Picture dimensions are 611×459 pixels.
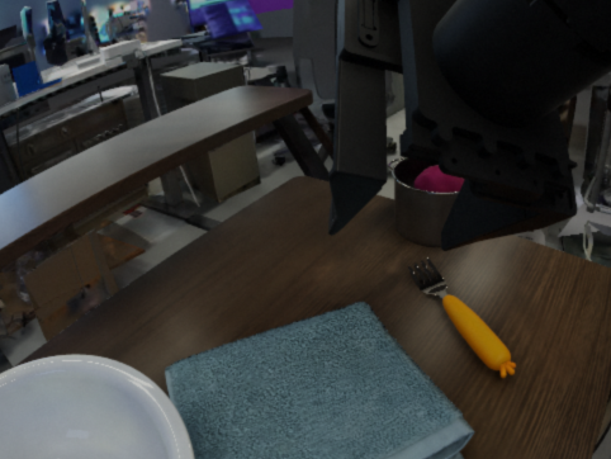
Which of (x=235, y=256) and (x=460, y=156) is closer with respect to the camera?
(x=460, y=156)

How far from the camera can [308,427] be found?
264 mm

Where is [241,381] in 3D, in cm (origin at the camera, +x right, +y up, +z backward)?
(-4.5, -10.6, -29.8)

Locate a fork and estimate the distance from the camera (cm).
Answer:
(470, 332), 32.3 cm

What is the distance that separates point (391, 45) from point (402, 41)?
0.01m

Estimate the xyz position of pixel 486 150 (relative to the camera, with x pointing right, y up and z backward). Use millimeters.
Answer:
(65, 30, -151)

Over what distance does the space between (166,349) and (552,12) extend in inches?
14.16

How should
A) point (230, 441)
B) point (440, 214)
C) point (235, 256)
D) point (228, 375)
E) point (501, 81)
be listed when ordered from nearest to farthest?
1. point (501, 81)
2. point (230, 441)
3. point (228, 375)
4. point (440, 214)
5. point (235, 256)

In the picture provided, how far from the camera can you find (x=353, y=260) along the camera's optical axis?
0.44m

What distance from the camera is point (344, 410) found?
0.882ft

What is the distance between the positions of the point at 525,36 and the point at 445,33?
0.04 meters

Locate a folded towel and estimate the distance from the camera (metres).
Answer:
[280,413], 0.275 metres

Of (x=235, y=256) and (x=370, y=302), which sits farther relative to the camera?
(x=235, y=256)

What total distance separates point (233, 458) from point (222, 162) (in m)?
1.90

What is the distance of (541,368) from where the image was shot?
0.986ft

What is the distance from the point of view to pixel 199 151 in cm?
41.7

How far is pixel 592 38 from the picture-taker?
0.339 ft

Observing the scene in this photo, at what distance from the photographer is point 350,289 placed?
40.6cm

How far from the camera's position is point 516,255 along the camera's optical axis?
42.3cm
